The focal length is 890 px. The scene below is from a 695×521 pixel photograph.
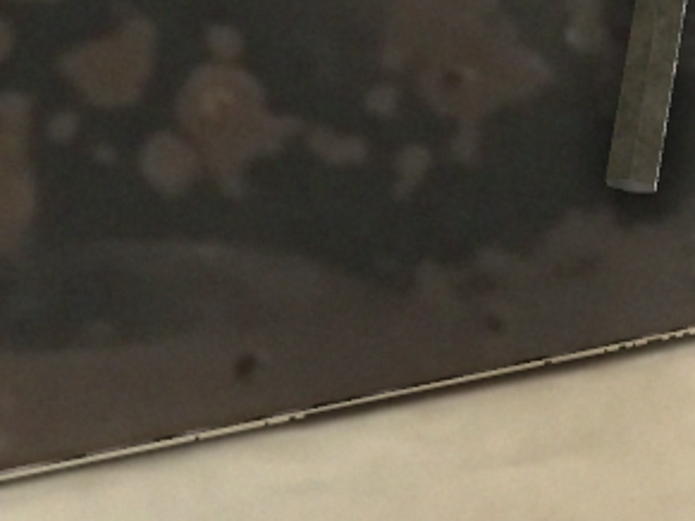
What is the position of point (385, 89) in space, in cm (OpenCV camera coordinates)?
(0.7, -3.0, 15.4)

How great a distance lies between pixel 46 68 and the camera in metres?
0.146

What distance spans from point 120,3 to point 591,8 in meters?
0.082

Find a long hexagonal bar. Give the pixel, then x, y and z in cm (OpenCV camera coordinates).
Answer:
(636, 92), at (5.2, -3.0, 15.2)

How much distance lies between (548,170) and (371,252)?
3.6 cm

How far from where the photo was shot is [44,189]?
14.5 cm

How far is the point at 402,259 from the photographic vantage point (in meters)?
0.153

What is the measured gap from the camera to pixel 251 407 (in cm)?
14.8

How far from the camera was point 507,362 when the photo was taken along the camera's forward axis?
6.10 inches

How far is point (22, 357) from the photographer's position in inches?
5.63

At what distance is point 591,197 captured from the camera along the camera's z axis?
0.522 feet

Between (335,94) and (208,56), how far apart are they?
0.070 ft

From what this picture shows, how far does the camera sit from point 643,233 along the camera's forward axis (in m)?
0.160

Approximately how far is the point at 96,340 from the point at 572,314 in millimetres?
79

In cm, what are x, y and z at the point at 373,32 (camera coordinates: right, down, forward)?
(0.5, -4.0, 15.4)
